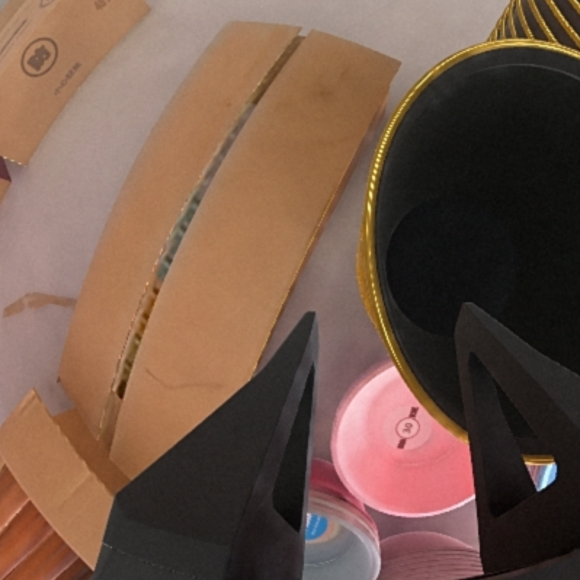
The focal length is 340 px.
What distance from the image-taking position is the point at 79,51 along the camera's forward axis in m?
0.672

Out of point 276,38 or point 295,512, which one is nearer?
point 295,512

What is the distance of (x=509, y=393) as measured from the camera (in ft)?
0.194

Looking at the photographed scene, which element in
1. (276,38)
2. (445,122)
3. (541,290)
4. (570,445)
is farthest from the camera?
(276,38)

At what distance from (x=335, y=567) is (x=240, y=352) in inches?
18.02

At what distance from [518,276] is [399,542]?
596mm

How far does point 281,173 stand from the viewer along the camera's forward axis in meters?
0.467

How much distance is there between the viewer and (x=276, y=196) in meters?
0.470

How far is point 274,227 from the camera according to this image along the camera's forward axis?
18.71 inches

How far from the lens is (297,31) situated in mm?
451

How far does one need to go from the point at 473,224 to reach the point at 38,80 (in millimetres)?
1116

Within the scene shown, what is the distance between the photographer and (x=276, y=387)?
64mm

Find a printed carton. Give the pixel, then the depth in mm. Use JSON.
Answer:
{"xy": [25, 105], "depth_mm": 662}

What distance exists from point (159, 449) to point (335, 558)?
380mm

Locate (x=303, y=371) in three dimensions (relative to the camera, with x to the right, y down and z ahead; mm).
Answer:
(3, 19, 76)

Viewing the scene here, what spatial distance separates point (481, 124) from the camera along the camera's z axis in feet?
0.673

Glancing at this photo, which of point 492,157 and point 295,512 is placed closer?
point 295,512

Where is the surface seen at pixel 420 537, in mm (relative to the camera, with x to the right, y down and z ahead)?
(248, 546, 553)
